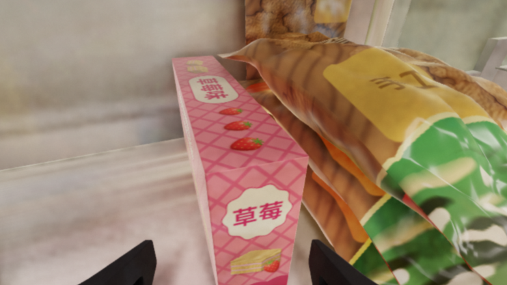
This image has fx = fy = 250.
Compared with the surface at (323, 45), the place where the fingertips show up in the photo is lower.
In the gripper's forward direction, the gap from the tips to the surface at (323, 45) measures 7 centimetres.
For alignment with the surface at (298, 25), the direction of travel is right.
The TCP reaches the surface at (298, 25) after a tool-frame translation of 6 centimetres to the right, 10 centimetres up and 20 centimetres forward.
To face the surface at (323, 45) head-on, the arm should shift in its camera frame up.
